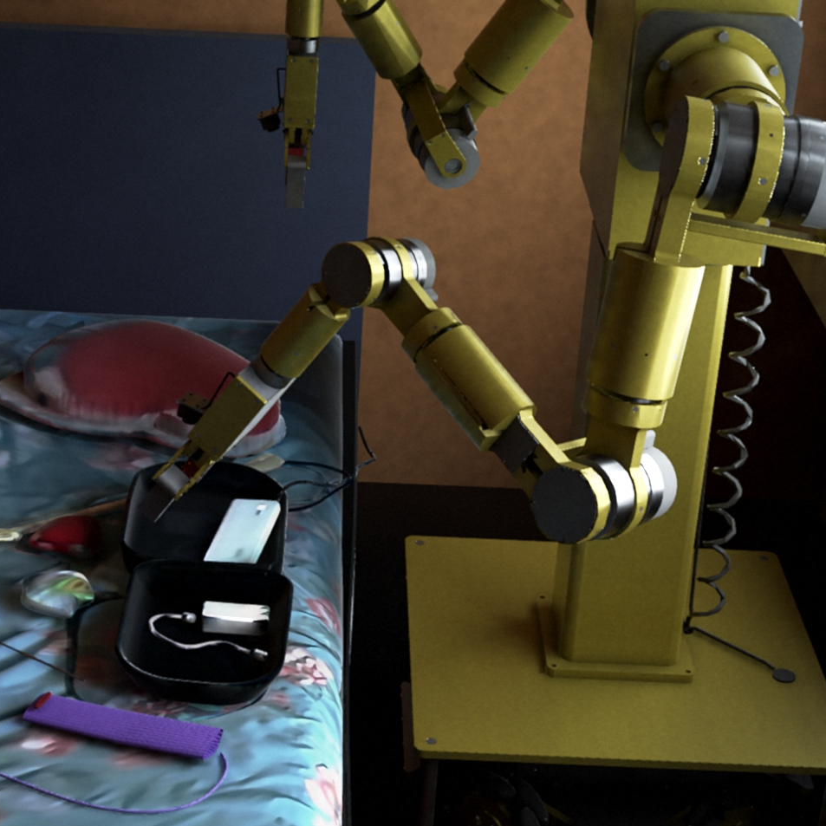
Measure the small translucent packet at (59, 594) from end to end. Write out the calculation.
Actual span ≈ 8.2 cm
Opposite edges: (21, 594), (93, 594)
Span in pixels = 93 − 21 = 72 px
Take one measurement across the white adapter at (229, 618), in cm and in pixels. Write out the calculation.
Actual span ≈ 7.4 cm
Opposite edges: (202, 616), (268, 621)
Span in pixels = √((268 − 202)² + (621 − 616)²) = 66 px
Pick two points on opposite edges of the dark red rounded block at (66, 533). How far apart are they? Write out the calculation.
Actual span ≈ 7.8 cm
Opposite edges: (40, 528), (101, 540)
Span in pixels = √((101 − 40)² + (540 − 528)²) = 62 px
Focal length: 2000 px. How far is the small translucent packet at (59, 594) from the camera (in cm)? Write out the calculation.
Depth = focal length × actual span ÷ span in pixels = 2000 × 8.2 ÷ 72 = 227.8 cm
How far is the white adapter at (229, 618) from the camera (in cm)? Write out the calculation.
Depth = focal length × actual span ÷ span in pixels = 2000 × 7.4 ÷ 66 = 224.2 cm
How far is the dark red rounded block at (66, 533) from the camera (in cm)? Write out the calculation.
Depth = focal length × actual span ÷ span in pixels = 2000 × 7.8 ÷ 62 = 251.6 cm
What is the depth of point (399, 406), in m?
3.40
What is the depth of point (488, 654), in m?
2.42
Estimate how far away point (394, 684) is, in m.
2.88
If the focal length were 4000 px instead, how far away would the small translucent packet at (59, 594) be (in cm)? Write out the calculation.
Depth = focal length × actual span ÷ span in pixels = 4000 × 8.2 ÷ 72 = 455.6 cm
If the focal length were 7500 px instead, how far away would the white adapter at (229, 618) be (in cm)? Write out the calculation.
Depth = focal length × actual span ÷ span in pixels = 7500 × 7.4 ÷ 66 = 840.9 cm
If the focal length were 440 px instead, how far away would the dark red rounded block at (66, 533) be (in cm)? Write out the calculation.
Depth = focal length × actual span ÷ span in pixels = 440 × 7.8 ÷ 62 = 55.4 cm
